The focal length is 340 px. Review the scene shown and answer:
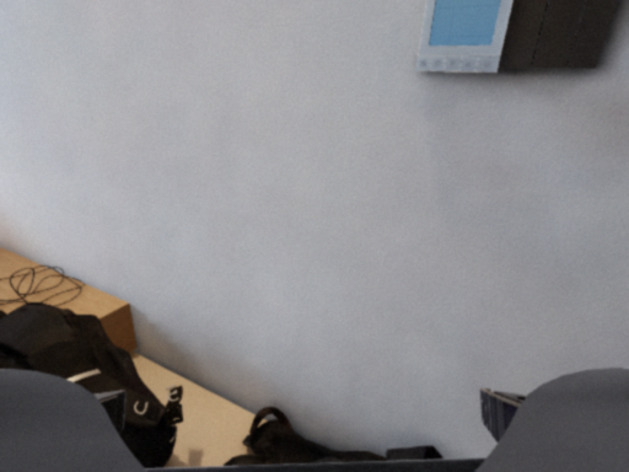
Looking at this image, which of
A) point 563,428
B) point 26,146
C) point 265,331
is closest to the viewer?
point 563,428

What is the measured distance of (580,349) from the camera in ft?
1.39

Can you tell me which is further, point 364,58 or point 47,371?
point 47,371

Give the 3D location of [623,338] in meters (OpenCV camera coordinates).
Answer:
(0.366, 0.121, 0.398)

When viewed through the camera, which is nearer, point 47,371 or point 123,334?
point 47,371

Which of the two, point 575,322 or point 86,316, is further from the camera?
point 86,316

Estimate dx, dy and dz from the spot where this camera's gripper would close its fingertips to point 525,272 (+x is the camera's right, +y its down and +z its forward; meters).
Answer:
(0.267, -0.004, 0.330)

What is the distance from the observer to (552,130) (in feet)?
1.21

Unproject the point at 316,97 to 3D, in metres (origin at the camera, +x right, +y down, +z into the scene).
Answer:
(0.003, -0.196, 0.476)

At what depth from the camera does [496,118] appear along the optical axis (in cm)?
38.7

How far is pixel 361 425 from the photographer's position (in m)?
0.63

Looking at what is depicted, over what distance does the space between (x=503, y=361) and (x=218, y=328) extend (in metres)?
0.55

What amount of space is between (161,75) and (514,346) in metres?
0.70

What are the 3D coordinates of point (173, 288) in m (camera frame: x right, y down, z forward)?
(-0.320, 0.119, 0.764)

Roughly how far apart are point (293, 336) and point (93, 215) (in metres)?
0.58

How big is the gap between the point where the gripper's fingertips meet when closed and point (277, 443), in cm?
68.6

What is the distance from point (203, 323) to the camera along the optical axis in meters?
0.76

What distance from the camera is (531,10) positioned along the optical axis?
336mm

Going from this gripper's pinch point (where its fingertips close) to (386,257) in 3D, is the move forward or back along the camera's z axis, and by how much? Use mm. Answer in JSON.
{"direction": "forward", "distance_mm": 410}

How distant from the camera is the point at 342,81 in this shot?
17.83 inches

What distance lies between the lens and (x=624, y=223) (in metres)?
0.36

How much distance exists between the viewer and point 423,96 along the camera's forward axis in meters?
0.41

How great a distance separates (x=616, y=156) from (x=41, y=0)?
994mm

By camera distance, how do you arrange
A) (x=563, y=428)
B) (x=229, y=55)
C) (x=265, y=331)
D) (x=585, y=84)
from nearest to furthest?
(x=563, y=428) < (x=585, y=84) < (x=229, y=55) < (x=265, y=331)

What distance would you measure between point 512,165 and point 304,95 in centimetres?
28.9

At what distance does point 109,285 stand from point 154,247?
250 millimetres

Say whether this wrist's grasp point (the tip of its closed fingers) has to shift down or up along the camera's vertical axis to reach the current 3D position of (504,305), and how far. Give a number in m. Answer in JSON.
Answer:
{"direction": "down", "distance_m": 0.042}
